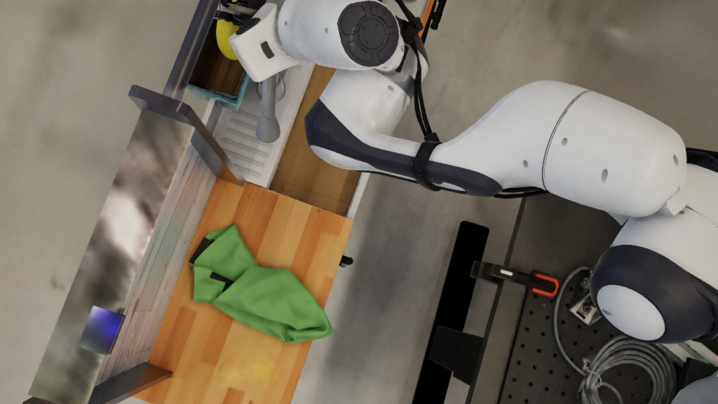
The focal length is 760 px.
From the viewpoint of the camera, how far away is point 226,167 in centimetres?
110.1

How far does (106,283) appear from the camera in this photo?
0.801 meters

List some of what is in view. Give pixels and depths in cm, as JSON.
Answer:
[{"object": "grey cable", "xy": [554, 323], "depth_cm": 112.8}, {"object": "green cloth", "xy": [278, 301], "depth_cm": 124.2}, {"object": "tap", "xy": [265, 133], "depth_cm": 115.3}]

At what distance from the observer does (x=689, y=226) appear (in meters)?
0.708

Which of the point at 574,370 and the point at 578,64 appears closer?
the point at 574,370

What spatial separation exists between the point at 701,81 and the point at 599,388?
46.73 inches

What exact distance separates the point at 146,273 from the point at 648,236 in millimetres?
638

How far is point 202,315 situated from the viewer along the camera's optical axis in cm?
126.3

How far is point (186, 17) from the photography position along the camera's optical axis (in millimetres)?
1889

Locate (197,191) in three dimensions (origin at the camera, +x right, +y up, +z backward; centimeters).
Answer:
(-24.8, 1.7, -116.5)

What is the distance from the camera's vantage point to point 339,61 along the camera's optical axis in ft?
2.691

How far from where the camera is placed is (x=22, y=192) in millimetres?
1807

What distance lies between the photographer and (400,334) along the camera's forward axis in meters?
1.857

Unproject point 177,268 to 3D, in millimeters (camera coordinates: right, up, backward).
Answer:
(-295, -107, -1233)

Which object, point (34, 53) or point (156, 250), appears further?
point (34, 53)

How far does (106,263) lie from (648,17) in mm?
1677

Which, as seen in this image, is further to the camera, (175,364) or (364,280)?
(364,280)

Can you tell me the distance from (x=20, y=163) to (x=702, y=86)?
5.689ft
